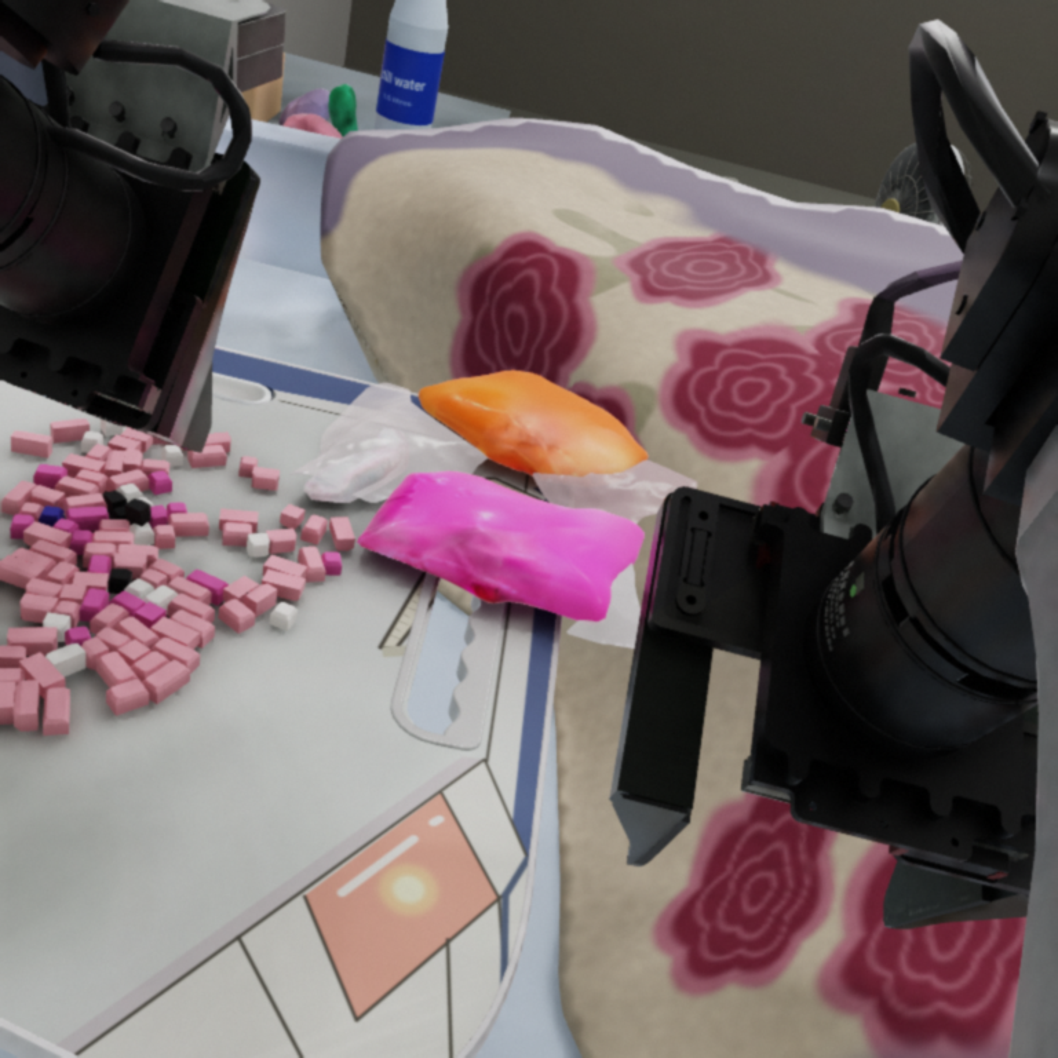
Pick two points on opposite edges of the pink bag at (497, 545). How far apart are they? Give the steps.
Real size ≈ 12.1 cm
Edge pixels: (379, 510), (634, 587)
Size in the image = √((634 - 379)² + (587 - 510)²) = 266 px
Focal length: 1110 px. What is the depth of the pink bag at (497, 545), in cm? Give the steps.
Depth = focal length × real size / size in the image = 1110 × 12.1 / 266 = 50.5 cm
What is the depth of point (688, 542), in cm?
34.3
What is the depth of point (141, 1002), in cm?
31.4
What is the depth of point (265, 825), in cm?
37.2
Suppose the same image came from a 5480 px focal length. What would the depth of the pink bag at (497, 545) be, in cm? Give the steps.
Depth = focal length × real size / size in the image = 5480 × 12.1 / 266 = 249.3 cm
